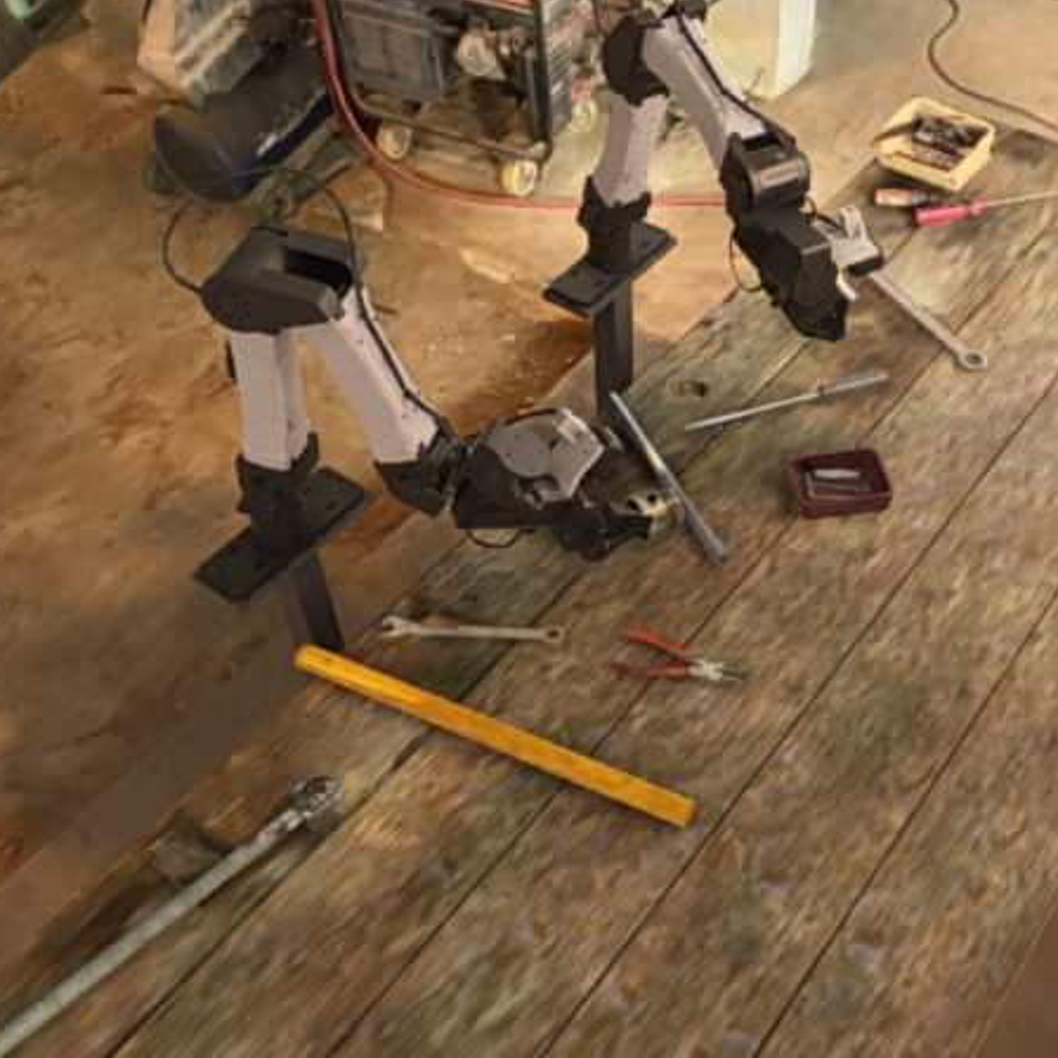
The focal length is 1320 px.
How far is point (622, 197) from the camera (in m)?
1.691
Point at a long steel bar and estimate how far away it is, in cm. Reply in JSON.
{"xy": [622, 412], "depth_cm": 161.8}
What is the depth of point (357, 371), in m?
1.235
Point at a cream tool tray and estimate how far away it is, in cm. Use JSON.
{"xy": [915, 112], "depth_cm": 206.1}
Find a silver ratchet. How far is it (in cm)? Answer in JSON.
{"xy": [322, 797], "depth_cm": 121.9}
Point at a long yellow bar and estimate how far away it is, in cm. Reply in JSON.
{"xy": [516, 738], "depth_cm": 128.4}
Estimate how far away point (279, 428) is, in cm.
133.0
